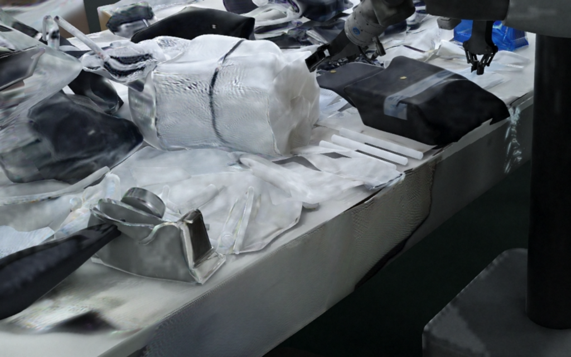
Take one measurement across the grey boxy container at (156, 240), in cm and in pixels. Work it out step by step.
Physical span: about 10.0 cm
Endpoints: (152, 278), (159, 217)
Span in the image = sqrt((159 - 152)^2 + (278 - 217)^2) = 61 px
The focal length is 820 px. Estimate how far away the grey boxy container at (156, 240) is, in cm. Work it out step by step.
Depth = focal length * physical span / span in the image = 820 * 10.0 / 61 = 134.4 cm
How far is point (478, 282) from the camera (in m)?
1.993
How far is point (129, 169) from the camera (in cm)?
163.8
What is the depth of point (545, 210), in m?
1.693
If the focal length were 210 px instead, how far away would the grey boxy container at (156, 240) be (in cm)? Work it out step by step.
Depth = focal length * physical span / span in the image = 210 * 10.0 / 61 = 34.4 cm
